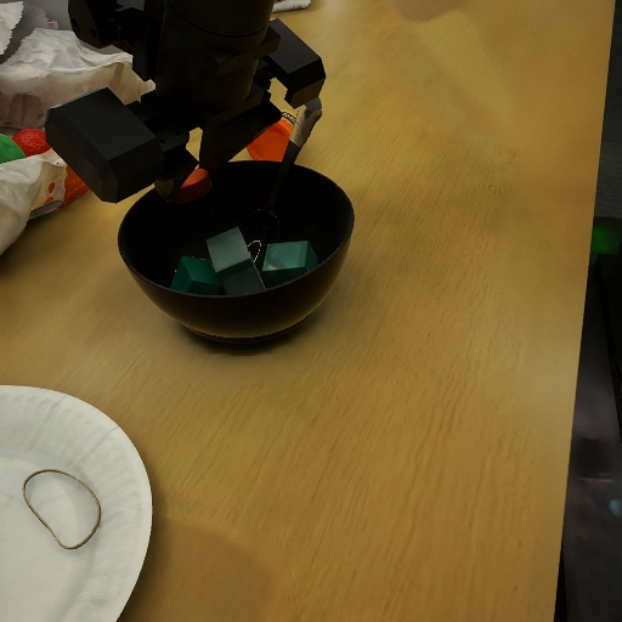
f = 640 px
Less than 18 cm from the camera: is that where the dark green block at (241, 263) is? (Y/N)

N

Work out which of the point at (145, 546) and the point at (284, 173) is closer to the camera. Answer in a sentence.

The point at (145, 546) is closer to the camera.

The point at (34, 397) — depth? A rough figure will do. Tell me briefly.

Approximately 41 cm.

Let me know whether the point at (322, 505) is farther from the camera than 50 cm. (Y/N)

N

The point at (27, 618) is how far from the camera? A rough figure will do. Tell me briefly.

Somewhere near 32 cm.

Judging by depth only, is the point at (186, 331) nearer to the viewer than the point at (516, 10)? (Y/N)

Y

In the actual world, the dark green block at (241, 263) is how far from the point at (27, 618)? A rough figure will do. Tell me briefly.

Somewhere around 25 cm.

